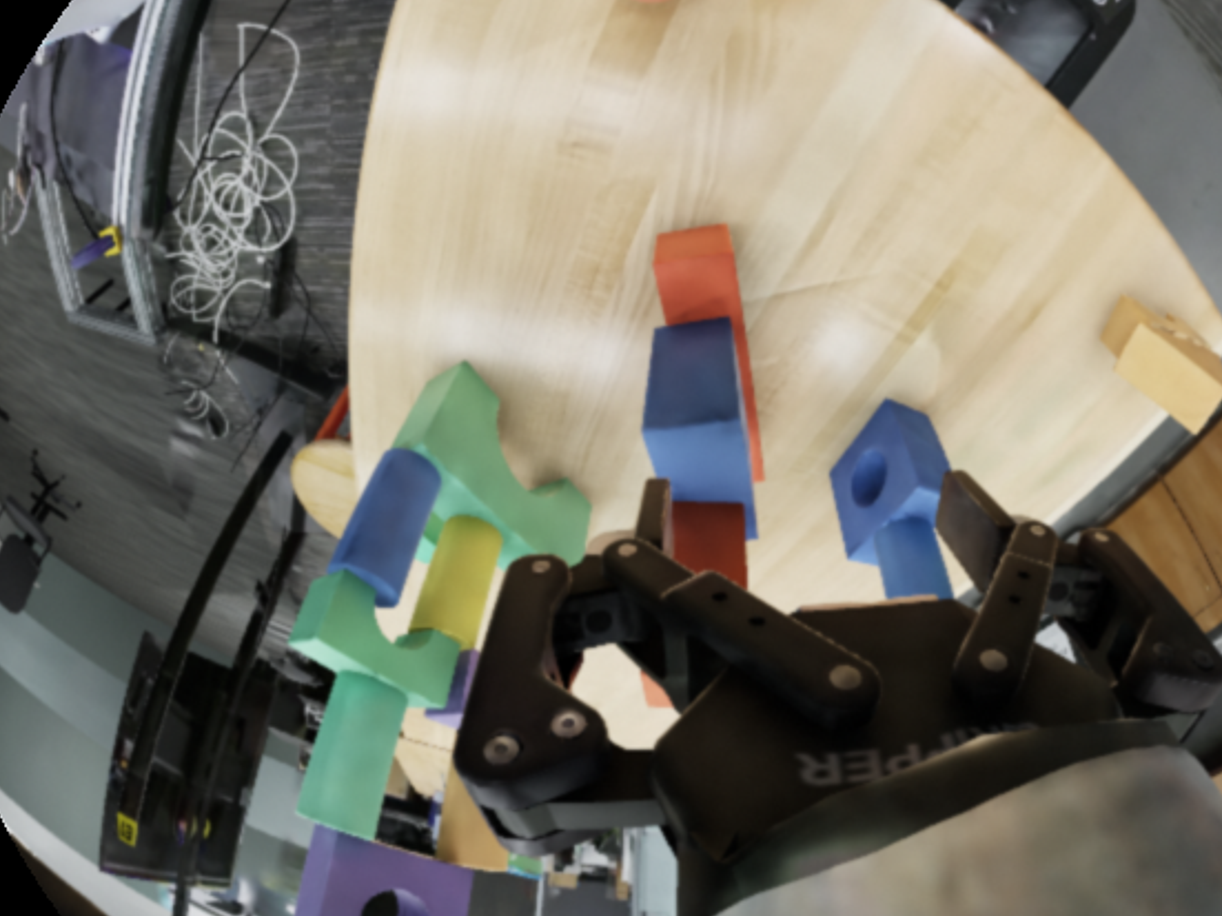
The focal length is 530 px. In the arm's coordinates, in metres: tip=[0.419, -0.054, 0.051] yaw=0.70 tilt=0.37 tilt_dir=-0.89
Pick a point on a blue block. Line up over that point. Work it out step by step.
Blue block: at (684, 431)
Going straight down, the gripper lands at: (761, 285)
Gap right in the image ≈ -0.039 m
Gap up in the image ≈ -0.003 m
Image right, in the arm's axes = (cos(yaw), sin(yaw)) = (cos(0.70), sin(0.70)) = (0.765, 0.644)
Image up, in the arm's axes = (-sin(yaw), cos(yaw)) = (-0.644, 0.765)
Move = gap right · image right + gap up · image up = -0.039 · (0.765, 0.644) + (-0.003) · (-0.644, 0.765) = (-0.028, -0.027) m
Target = tip + move = (0.419, -0.054) + (-0.028, -0.027) = (0.391, -0.081) m
Length of the move = √((-0.028)² + (-0.027)²) = 0.039 m
Lined up before the move (within 0.02 m)? 0.039 ≥ 0.02, so no
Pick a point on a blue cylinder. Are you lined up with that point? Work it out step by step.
Blue cylinder: at (395, 540)
Going straight down, the gripper lands at: (761, 285)
Gap right in the image ≈ -0.175 m
Gap up in the image ≈ -0.050 m
Image right, in the arm's axes = (cos(yaw), sin(yaw)) = (cos(0.70), sin(0.70)) = (0.765, 0.644)
Image up, in the arm's axes = (-sin(yaw), cos(yaw)) = (-0.644, 0.765)
Move = gap right · image right + gap up · image up = -0.175 · (0.765, 0.644) + (-0.050) · (-0.644, 0.765) = (-0.102, -0.151) m
Target = tip + move = (0.419, -0.054) + (-0.102, -0.151) = (0.317, -0.205) m
Length of the move = √((-0.102)² + (-0.151)²) = 0.182 m
Lined up (within 0.02 m)? 0.182 ≥ 0.02, so no
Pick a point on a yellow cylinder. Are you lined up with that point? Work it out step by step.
Yellow cylinder: at (460, 555)
Going straight down, the gripper lands at: (761, 285)
Gap right in the image ≈ -0.166 m
Gap up in the image ≈ -0.096 m
Image right, in the arm's axes = (cos(yaw), sin(yaw)) = (cos(0.70), sin(0.70)) = (0.765, 0.644)
Image up, in the arm's axes = (-sin(yaw), cos(yaw)) = (-0.644, 0.765)
Move = gap right · image right + gap up · image up = -0.166 · (0.765, 0.644) + (-0.096) · (-0.644, 0.765) = (-0.065, -0.180) m
Target = tip + move = (0.419, -0.054) + (-0.065, -0.180) = (0.354, -0.234) m
Length of the move = √((-0.065)² + (-0.180)²) = 0.191 m
Lined up (within 0.02 m)? 0.191 ≥ 0.02, so no
